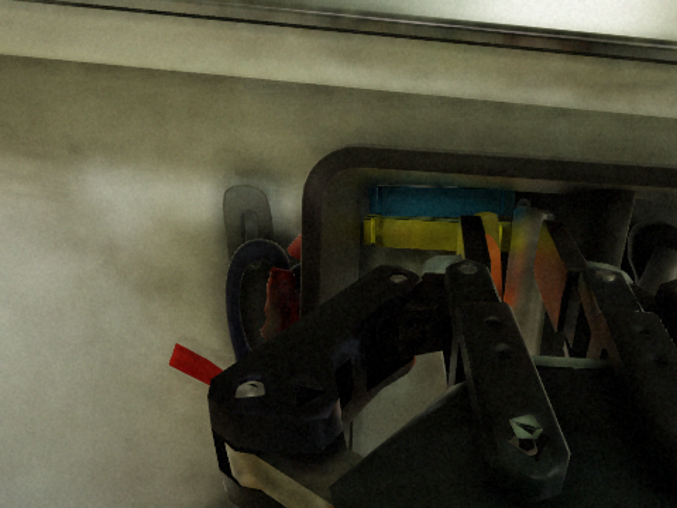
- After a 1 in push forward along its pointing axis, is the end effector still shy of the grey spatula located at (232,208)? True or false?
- true
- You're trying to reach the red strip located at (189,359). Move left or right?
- Should be left.
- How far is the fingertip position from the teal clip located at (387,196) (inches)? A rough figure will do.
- I estimate 2 in.
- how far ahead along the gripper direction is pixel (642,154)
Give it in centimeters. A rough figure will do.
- Pixel (642,154) is 6 cm ahead.
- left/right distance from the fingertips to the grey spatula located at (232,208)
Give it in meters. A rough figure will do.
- 0.11 m to the left to line up with the grey spatula located at (232,208).
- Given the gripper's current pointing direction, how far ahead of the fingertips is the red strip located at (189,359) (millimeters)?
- Still 34 mm.
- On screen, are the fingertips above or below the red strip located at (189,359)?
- In the shot, the fingertips are above the red strip located at (189,359).
